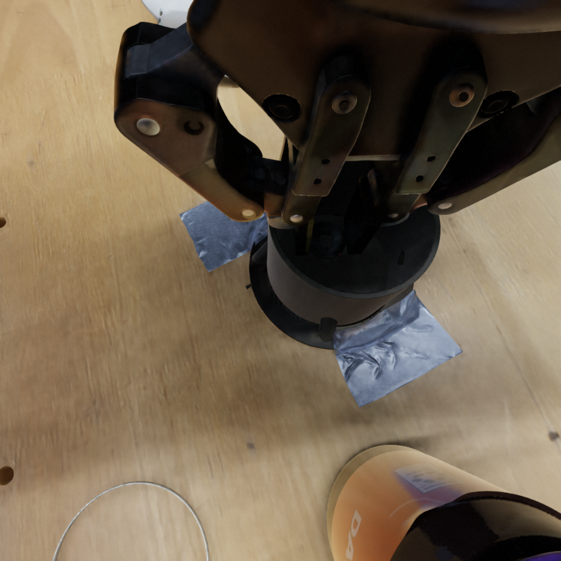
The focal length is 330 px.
Prompt: In terms of distance from the camera, by what margin does pixel (x=7, y=350) exceed pixel (x=503, y=68), in cm? Format: JSON
Response: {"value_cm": 13}

Prompt: Which lies at the greater depth: pixel (x=219, y=255) or pixel (x=269, y=219)? Format: JSON
Response: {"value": "pixel (x=219, y=255)"}

Prompt: Depth to pixel (x=188, y=313), please. Use cm. Format: JSON
Response: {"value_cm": 21}

Prompt: Q: distance between pixel (x=503, y=68) and pixel (x=525, y=170), in cm? Format: JSON
Response: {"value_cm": 4}

